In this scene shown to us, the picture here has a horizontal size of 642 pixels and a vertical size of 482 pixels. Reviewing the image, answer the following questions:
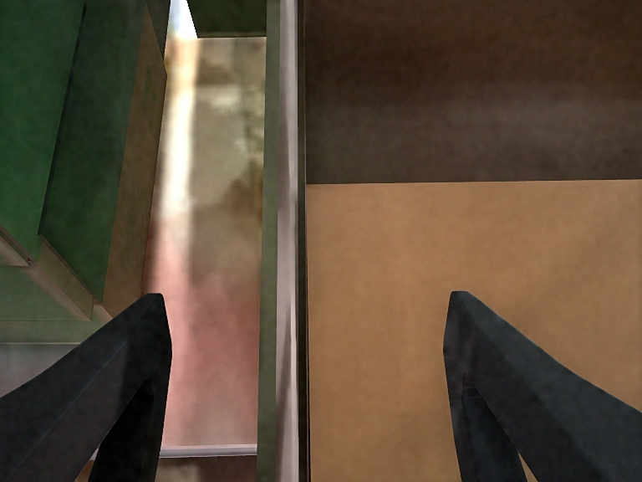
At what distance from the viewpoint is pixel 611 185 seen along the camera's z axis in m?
0.153

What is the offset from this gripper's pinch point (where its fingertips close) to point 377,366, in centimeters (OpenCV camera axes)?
(1.6, 1.6, 3.9)

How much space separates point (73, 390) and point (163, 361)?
3.6cm

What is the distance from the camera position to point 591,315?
15.5cm

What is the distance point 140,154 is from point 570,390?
0.425 m

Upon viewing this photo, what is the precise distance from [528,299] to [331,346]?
0.159 ft

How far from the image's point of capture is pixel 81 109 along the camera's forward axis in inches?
13.21

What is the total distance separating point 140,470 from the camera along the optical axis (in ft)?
0.323

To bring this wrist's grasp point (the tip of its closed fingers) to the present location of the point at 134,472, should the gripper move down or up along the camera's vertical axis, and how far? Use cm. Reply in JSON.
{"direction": "down", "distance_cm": 2.1}

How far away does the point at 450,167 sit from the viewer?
22.3 centimetres

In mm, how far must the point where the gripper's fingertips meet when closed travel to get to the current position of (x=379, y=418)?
52

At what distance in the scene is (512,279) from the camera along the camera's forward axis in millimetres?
154

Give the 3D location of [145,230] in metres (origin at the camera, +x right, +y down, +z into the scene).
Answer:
(-0.130, -0.008, 0.478)

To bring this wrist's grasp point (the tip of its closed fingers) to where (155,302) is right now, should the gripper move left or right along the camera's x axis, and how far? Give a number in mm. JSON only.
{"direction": "left", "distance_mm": 25}

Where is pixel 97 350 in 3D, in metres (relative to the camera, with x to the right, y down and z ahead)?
(-0.030, 0.015, 0.086)

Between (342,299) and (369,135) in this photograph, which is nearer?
(342,299)

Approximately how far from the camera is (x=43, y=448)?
6.6cm

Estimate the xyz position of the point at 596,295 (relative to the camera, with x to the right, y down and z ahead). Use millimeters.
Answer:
(66, 13, 154)

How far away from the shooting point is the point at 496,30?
0.249 meters

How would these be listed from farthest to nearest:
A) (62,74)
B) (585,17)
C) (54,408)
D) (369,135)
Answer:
(62,74) → (585,17) → (369,135) → (54,408)

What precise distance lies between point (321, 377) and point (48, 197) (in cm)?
19.5

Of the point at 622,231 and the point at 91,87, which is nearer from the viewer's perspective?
the point at 622,231

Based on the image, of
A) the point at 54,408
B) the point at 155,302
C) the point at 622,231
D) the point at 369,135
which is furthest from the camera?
the point at 369,135

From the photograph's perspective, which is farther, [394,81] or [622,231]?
[394,81]

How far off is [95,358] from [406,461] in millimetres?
96

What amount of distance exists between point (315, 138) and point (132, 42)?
256 mm

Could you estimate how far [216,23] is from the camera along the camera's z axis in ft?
1.809
